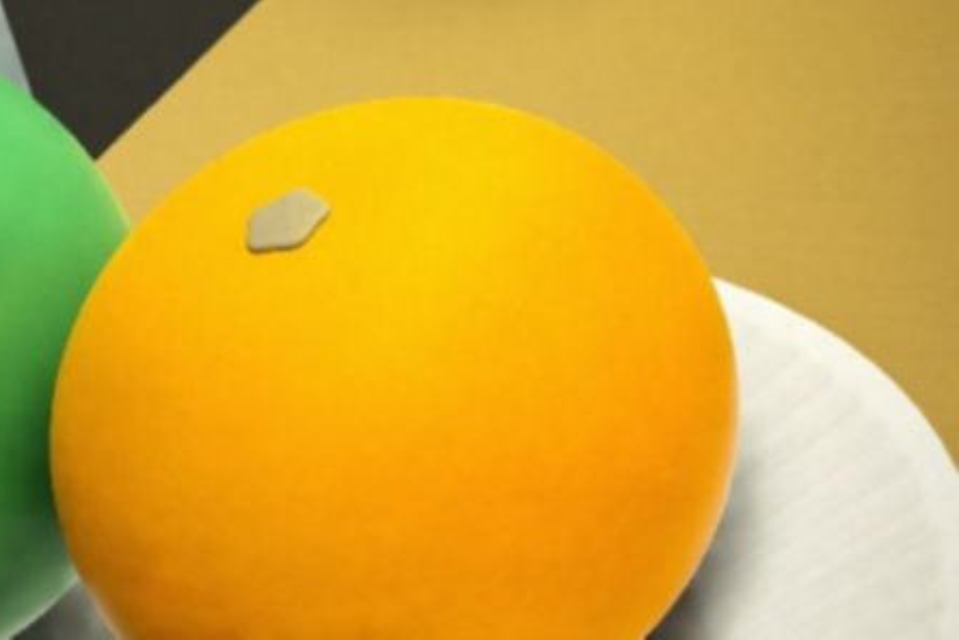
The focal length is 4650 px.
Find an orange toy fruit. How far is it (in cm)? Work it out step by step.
Location: (372, 444)
Opposite edges: (60, 368), (736, 368)
Apparent size = 736 - 60 = 676 px
Physical size ≈ 7.4 cm
Distance from the camera = focal length * physical size / apparent size = 4650 * 7.4 / 676 = 50.9 cm
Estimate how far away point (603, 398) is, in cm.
48.9
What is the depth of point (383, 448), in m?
0.48
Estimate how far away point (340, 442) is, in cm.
48.4
